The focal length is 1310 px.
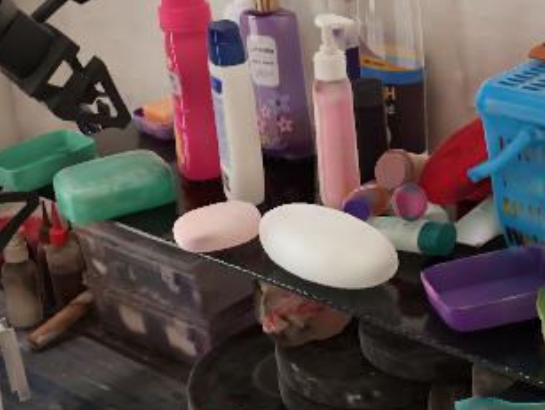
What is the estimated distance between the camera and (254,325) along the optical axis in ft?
5.030

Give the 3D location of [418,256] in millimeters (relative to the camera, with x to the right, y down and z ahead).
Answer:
(129, 46, 1156)

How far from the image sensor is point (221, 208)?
48.00 inches

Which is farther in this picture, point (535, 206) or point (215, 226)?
point (215, 226)

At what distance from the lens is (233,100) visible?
1231mm

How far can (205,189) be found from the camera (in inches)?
52.81

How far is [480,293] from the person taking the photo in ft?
3.523

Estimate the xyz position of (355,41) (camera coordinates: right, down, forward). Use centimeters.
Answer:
(8.6, -16.7, 134.6)

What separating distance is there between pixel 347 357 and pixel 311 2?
0.387 metres

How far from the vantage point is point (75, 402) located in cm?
152.8

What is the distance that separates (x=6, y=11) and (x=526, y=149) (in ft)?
1.628

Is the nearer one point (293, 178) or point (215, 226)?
point (215, 226)

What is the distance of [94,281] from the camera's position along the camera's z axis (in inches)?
64.38

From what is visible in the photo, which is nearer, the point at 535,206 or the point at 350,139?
the point at 535,206

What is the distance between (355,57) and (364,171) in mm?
124

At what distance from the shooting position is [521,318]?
1.028m

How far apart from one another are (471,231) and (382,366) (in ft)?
0.631
